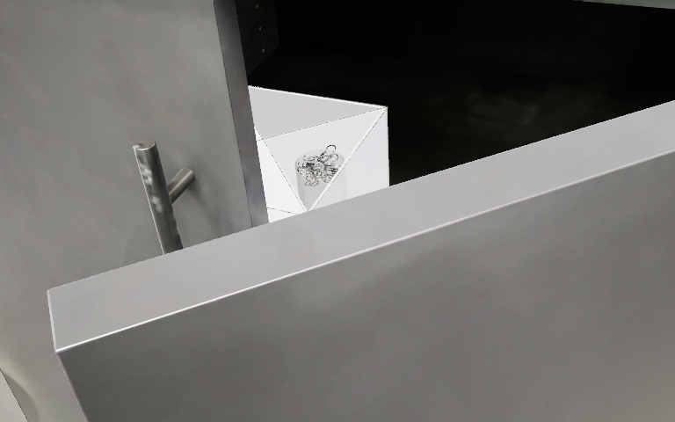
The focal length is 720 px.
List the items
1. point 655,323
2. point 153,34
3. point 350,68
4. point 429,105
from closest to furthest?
point 655,323 → point 153,34 → point 429,105 → point 350,68

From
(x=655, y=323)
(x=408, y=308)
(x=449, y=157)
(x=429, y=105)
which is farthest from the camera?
(x=429, y=105)

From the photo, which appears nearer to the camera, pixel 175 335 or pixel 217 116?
pixel 175 335

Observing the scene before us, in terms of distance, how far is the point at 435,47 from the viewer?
95.5 centimetres

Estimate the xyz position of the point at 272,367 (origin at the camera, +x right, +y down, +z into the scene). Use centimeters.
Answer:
(-1.5, 3.6, 16.7)

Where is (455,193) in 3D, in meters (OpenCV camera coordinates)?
(0.028, -0.004, 0.172)

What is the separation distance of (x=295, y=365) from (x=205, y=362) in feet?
0.07

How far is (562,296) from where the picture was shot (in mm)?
197

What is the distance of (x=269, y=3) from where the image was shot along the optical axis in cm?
99.7

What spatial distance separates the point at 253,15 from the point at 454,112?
30.8cm

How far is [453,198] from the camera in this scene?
17.1 cm

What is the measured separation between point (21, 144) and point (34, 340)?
0.744 feet

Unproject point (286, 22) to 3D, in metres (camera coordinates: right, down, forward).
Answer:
(-0.073, -0.268, 1.021)

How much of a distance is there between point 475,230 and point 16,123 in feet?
1.22

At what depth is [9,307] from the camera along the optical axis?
1.964 ft

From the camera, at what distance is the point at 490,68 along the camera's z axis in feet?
3.09

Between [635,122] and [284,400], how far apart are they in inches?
4.61

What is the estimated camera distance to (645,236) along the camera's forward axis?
19.6cm

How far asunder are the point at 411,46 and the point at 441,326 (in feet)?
2.71

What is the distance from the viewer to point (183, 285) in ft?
0.50

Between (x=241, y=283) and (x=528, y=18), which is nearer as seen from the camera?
(x=241, y=283)

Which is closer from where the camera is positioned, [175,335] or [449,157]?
[175,335]

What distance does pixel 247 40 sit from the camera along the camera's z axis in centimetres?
95.9
